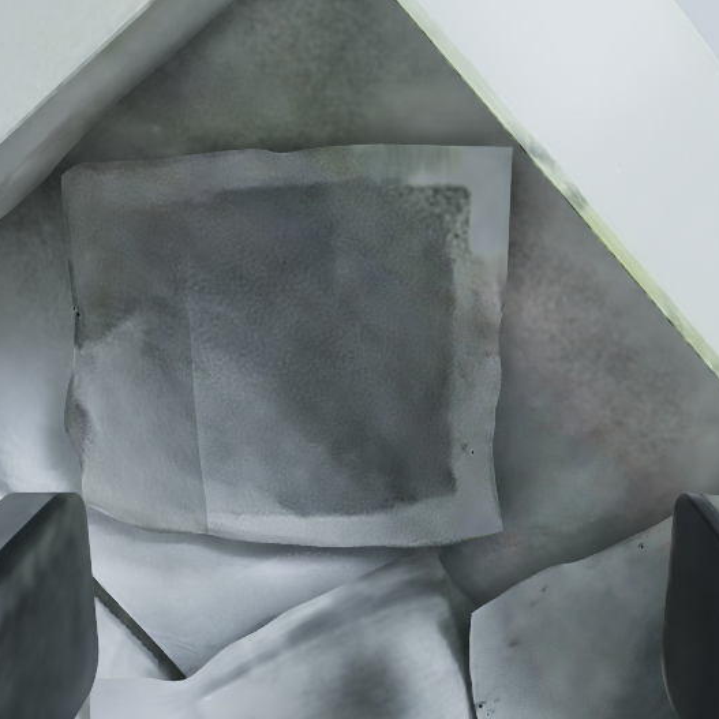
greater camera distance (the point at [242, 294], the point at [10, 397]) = point at [10, 397]
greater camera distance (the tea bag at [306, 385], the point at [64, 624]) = tea bag at [306, 385]
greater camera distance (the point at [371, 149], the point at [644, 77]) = point at [371, 149]
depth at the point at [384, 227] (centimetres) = 11.9
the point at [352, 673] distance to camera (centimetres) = 13.2
